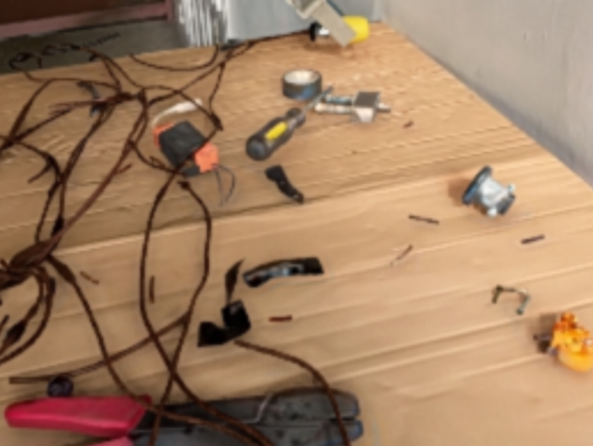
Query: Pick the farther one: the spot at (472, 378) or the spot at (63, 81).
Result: The more distant is the spot at (63, 81).
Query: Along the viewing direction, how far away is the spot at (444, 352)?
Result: 40.1 cm from the camera.
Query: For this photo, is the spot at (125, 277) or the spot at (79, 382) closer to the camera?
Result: The spot at (79, 382) sits closer.
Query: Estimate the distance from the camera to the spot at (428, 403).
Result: Roughly 37.3 cm from the viewpoint.
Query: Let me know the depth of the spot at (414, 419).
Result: It's roughly 36.4 cm from the lens.
